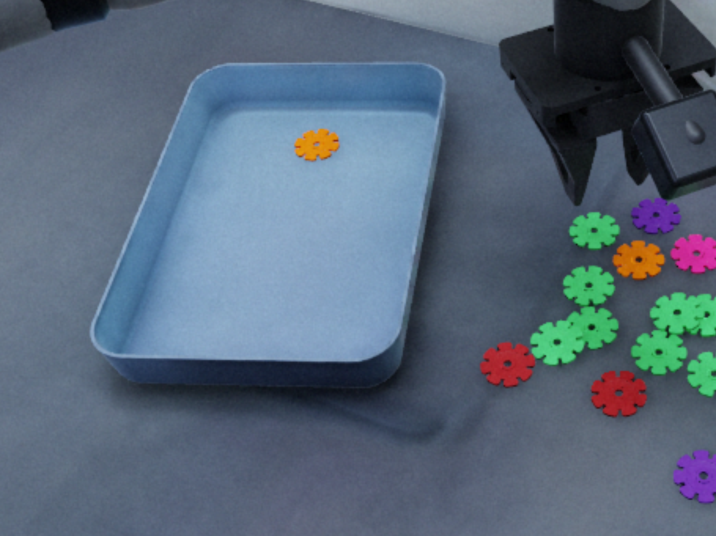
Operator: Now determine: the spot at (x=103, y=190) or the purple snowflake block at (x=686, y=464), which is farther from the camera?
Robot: The spot at (x=103, y=190) is farther.
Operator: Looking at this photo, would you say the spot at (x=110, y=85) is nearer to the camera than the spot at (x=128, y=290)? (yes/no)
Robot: no
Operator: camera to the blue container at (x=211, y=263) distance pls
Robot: That's 745 mm.
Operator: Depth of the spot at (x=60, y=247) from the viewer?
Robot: Around 784 mm.
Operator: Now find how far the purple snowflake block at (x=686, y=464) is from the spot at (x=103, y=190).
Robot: Just about 454 mm.
